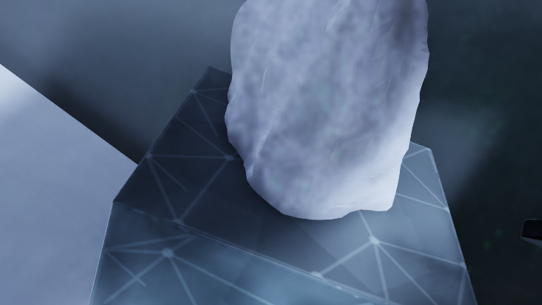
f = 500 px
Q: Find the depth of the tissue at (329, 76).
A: 5.5 inches from the camera.
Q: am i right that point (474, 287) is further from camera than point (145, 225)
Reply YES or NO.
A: YES
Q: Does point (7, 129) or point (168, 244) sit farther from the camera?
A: Point (7, 129) lies farther out.
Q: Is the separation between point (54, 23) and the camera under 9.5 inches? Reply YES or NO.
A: NO
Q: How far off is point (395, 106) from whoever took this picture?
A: 5.8 inches or so.
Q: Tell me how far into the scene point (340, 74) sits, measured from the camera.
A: About 5.4 inches from the camera.
